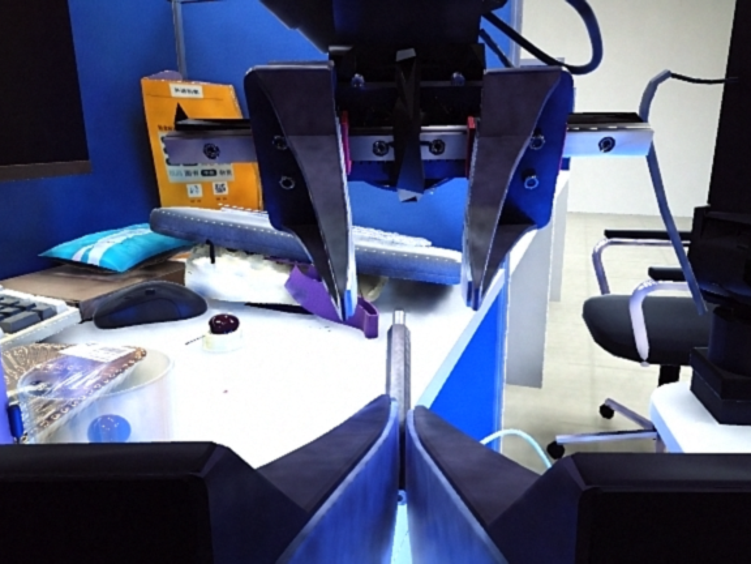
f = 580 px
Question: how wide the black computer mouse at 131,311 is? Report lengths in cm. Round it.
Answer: 5 cm

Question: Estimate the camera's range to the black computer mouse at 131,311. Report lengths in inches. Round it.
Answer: 26 in

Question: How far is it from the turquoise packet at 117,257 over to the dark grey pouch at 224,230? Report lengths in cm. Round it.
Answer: 16 cm

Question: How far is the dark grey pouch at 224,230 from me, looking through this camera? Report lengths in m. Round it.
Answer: 0.71 m

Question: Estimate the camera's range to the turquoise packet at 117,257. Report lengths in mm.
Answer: 755 mm

